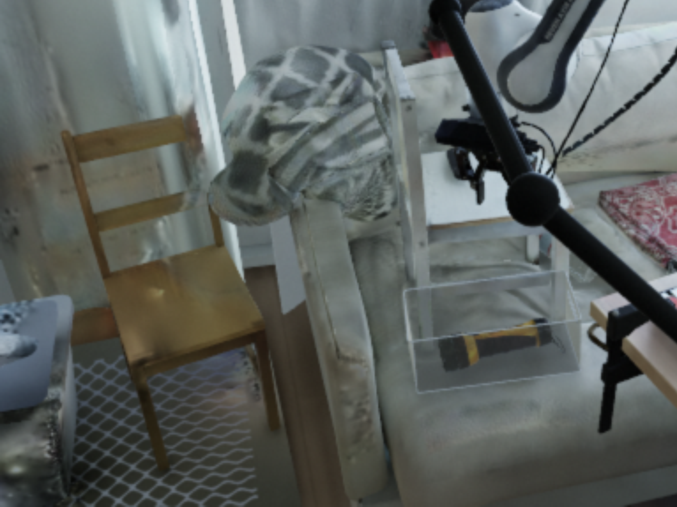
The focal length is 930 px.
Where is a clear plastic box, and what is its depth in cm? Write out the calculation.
Position in the image: (550, 340)
Edges: (408, 341), (581, 319)
Size in the image = √((581 − 408)² + (341 − 319)²) = 174 px
Real size ≈ 29.6 cm
Distance = focal length × real size ÷ size in the image = 930 × 29.6 ÷ 174 = 158.2 cm
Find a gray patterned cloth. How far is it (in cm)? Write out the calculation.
Position in the image: (327, 149)
Edges: (315, 129), (337, 169)
Size in the image = √((337 − 315)² + (169 − 129)²) = 46 px
Real size ≈ 9.2 cm
Distance = focal length × real size ÷ size in the image = 930 × 9.2 ÷ 46 = 186.0 cm
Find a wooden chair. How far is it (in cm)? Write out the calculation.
Position in the image: (158, 308)
Edges: (109, 301), (234, 265)
Size in the image = √((234 − 109)² + (301 − 265)²) = 130 px
Real size ≈ 27.4 cm
Distance = focal length × real size ÷ size in the image = 930 × 27.4 ÷ 130 = 196.0 cm
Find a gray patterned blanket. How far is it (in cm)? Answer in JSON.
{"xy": [296, 69], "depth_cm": 190.6}
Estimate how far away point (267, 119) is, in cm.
179.5
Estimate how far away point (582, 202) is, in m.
2.250
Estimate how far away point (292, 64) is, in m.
1.915
